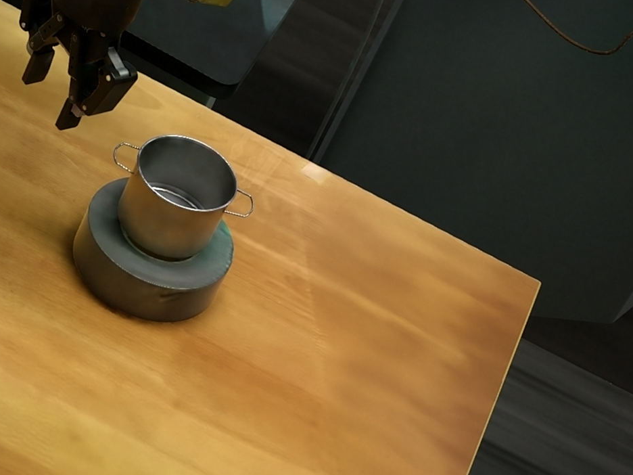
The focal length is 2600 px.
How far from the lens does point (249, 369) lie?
2.362 meters

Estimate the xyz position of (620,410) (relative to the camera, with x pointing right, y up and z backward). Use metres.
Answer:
(0.426, -0.242, -3.646)

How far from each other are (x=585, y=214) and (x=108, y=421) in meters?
1.445

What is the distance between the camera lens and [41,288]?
91.96 inches

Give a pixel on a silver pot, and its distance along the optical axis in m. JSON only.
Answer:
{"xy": [193, 179], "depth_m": 2.402}

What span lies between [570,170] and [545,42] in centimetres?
25.4

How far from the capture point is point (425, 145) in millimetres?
3405

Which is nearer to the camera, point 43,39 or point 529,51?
point 43,39

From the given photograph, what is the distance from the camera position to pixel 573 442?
11.693ft

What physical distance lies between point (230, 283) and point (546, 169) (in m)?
1.136

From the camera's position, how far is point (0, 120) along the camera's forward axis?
2.472 m

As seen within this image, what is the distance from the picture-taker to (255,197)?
8.299ft

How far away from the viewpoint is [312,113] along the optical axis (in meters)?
3.854

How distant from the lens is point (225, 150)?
256.2 centimetres

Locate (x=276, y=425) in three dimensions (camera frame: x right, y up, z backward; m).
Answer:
(-0.035, -0.168, -2.325)

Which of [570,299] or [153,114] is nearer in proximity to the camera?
[153,114]

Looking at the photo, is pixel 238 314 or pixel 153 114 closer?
pixel 238 314

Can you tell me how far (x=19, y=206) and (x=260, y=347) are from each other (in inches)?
10.17
